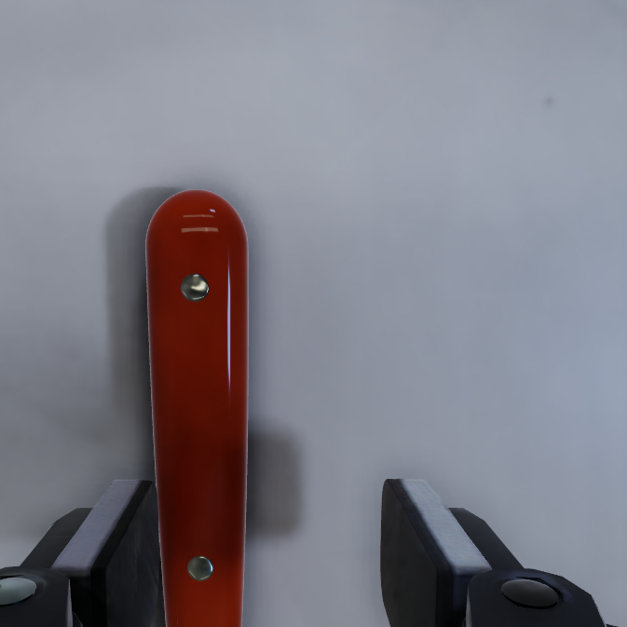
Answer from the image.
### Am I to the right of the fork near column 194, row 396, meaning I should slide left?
yes

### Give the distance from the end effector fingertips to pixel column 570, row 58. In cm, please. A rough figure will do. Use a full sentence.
The gap from the gripper tips to pixel column 570, row 58 is around 10 cm.

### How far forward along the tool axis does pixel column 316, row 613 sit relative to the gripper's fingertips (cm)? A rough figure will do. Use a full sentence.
The fingertips would draw even with pixel column 316, row 613 after a forward move of 2 cm.

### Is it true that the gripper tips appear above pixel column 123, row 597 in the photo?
Yes.

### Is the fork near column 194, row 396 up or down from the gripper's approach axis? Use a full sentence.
To aim directly at the fork near column 194, row 396, the end effector must shift, in its own frame, up.

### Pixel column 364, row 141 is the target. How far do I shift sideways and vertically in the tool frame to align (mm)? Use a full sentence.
Aligning the claw with pixel column 364, row 141 in the gripper frame takes 18 mm right and 67 mm up.

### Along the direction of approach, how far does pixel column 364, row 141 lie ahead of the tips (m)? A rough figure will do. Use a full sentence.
Moving straight along its axis, the tool tip reaches the level of pixel column 364, row 141 after 0.02 m.

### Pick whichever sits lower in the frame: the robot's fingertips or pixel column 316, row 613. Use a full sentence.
In the frame, pixel column 316, row 613 appears lower than the robot's fingertips.

